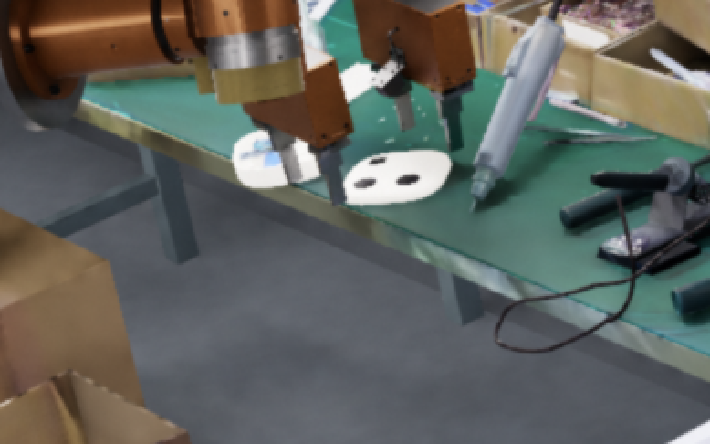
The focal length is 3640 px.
From the lens, the white housing cover at <407, 169> is about 377 cm away.
The distance between the lens and pixel <656, 2> is 385 cm.
Pixel <132, 200> lies at roughly 552 cm from the camera.
